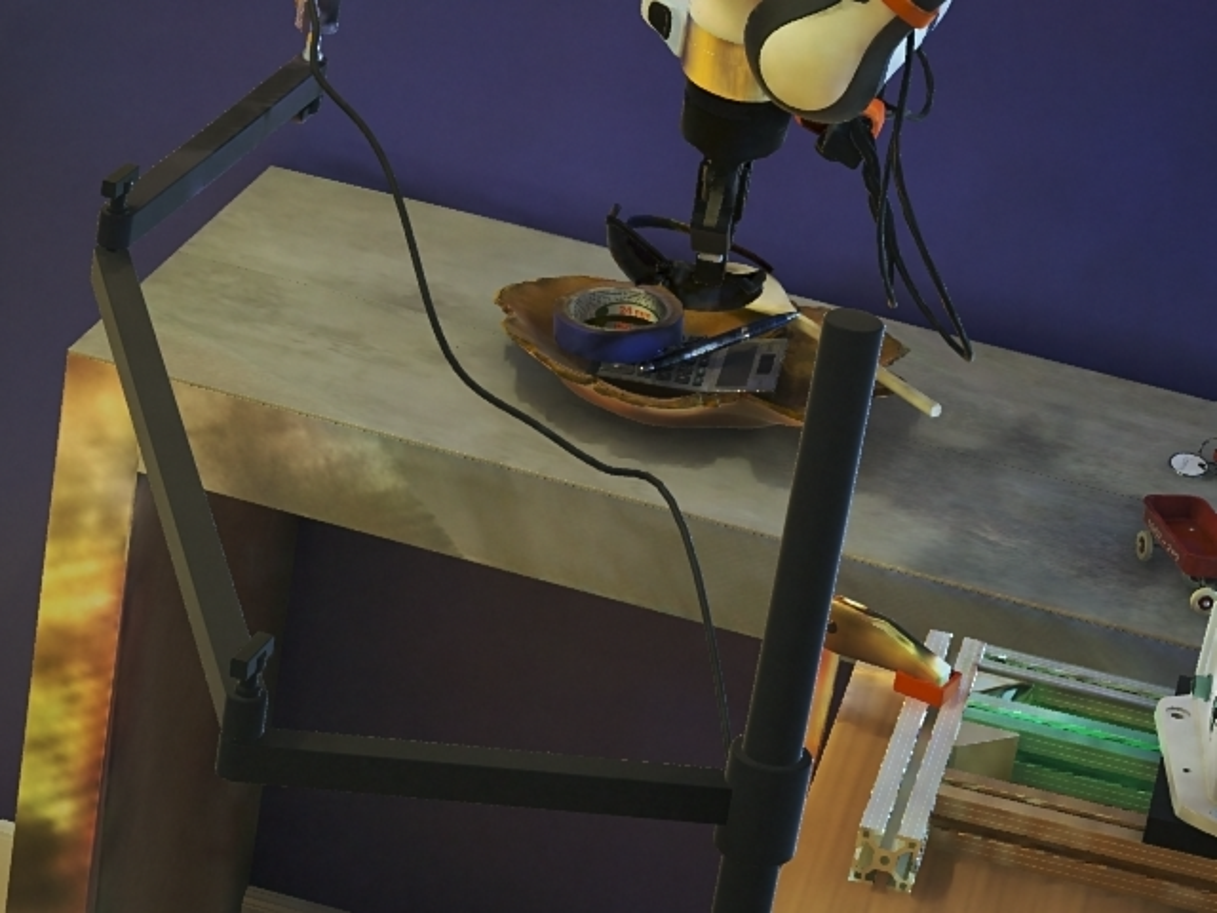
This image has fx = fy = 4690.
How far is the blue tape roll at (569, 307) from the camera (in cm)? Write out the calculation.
Physical size ≈ 9.6 cm
Edges: (553, 322), (682, 322)
Size in pixels = 682 - 553 = 129 px
Distance from the camera = focal length * physical size / size in pixels = 4690 * 9.6 / 129 = 349.0 cm
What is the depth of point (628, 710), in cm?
393.3
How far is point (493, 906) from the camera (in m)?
4.038
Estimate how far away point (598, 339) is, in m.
3.480
